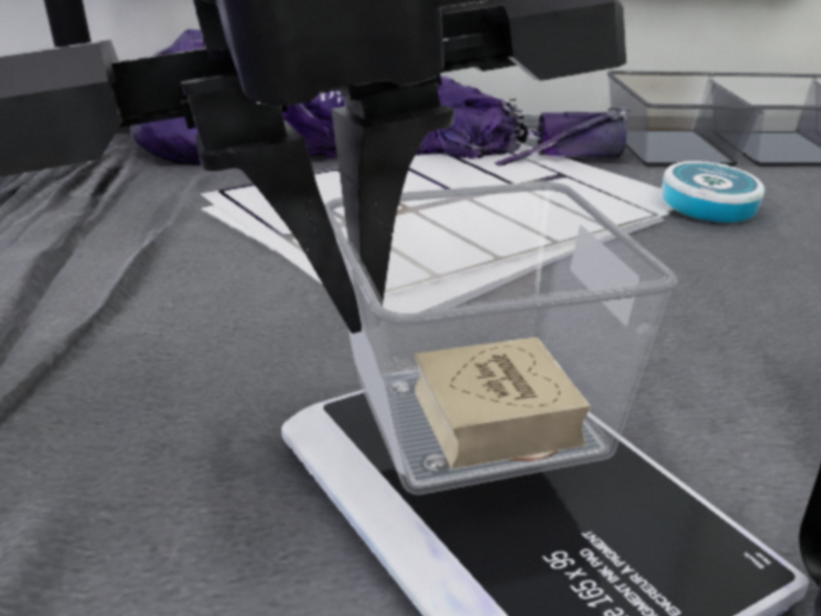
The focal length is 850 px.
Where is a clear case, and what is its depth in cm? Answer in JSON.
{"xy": [456, 356], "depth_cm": 25.9}
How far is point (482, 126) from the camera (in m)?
0.720
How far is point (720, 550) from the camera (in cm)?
31.6
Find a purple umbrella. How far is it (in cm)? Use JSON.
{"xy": [484, 112], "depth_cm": 72.0}
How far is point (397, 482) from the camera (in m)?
0.339
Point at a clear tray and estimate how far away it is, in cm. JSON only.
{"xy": [768, 118], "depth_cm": 74.0}
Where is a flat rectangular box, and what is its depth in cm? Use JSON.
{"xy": [572, 602], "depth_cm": 28.9}
